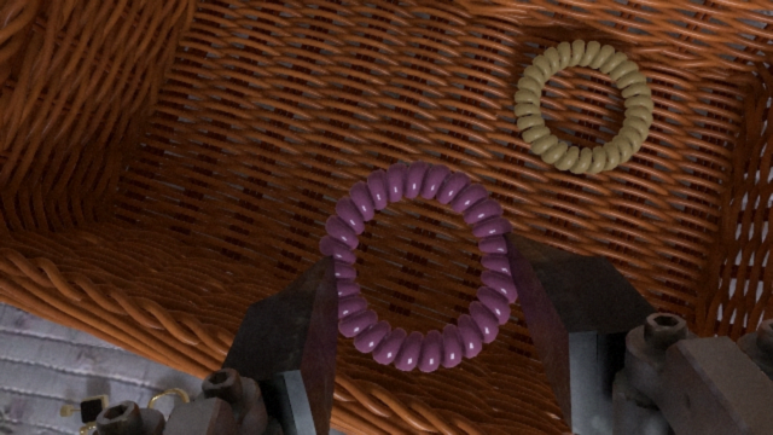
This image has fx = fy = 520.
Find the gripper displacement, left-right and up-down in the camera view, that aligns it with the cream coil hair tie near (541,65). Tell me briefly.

Slide 5.4 cm to the right and 4.4 cm up.

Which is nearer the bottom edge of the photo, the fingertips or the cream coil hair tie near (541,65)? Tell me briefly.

The fingertips are closer to the bottom edge than the cream coil hair tie near (541,65).

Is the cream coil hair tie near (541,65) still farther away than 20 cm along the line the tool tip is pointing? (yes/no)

No.

